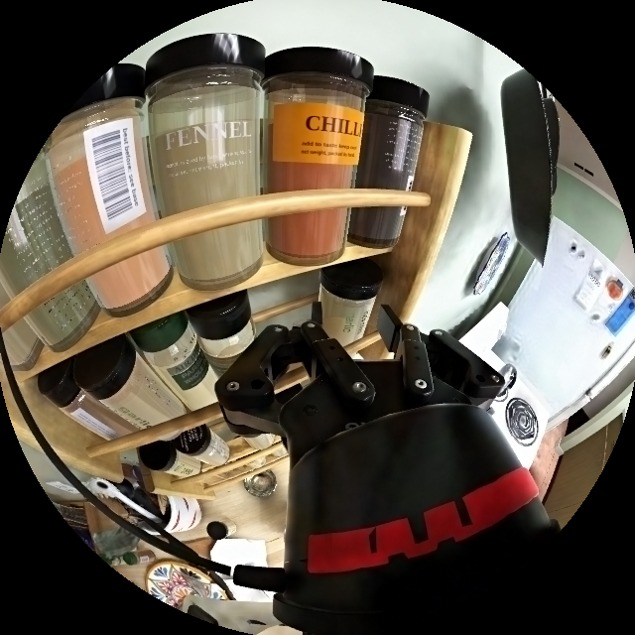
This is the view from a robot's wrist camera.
Question: How much more distant than the point at (393, 316) is the point at (514, 401)? I need it in cm. Reply in plain English.
Answer: Roughly 53.1 cm farther from the camera.

Question: How much more distant than the point at (374, 84) is the frying pan at (529, 212)? I need it in cm. Reply in plain English.
Answer: Roughly 6.0 cm farther from the camera.

Question: How much more distant than the point at (196, 126) is the point at (553, 327)? I need it in cm. Reply in plain English.
Answer: Roughly 55.9 cm farther from the camera.

Question: How much more distant than the point at (408, 225) is the point at (508, 436)? I need it in cm. Reply in plain English.
Answer: Roughly 42.9 cm farther from the camera.

